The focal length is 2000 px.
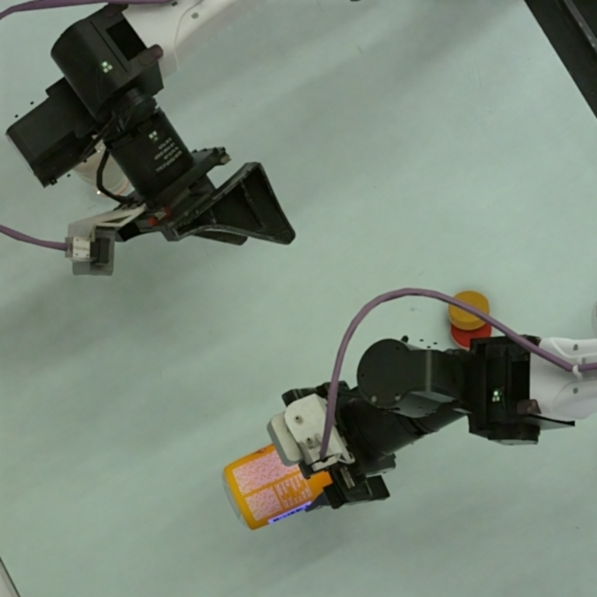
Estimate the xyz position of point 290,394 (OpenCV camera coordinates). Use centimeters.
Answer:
(-0.7, 8.2, 170.5)

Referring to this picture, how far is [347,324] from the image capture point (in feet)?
6.33

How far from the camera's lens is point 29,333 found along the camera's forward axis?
1.95m

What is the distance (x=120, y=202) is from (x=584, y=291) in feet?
1.58

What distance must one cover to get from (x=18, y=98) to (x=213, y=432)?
1.295 ft

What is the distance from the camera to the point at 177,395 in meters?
1.93

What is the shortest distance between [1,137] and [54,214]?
0.321ft

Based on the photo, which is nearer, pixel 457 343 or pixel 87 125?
pixel 87 125

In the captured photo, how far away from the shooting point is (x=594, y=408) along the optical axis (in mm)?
1602

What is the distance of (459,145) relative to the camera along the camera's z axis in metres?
1.96

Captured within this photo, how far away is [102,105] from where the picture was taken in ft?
5.24

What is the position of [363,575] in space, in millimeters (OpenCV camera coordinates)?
(61, 260, 1879)

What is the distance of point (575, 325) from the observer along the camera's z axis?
1.91 metres

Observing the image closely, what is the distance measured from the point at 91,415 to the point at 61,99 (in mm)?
393

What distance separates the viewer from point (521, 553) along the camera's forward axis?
187.1cm

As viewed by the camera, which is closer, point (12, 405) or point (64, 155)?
point (64, 155)

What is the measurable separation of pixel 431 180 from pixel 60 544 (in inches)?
19.76

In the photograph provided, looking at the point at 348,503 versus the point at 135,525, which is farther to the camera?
the point at 135,525

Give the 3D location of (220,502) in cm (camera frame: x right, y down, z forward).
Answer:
(-7.4, 19.4, 190.4)

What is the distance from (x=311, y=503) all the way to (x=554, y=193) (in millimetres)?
403

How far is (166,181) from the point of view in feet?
5.55
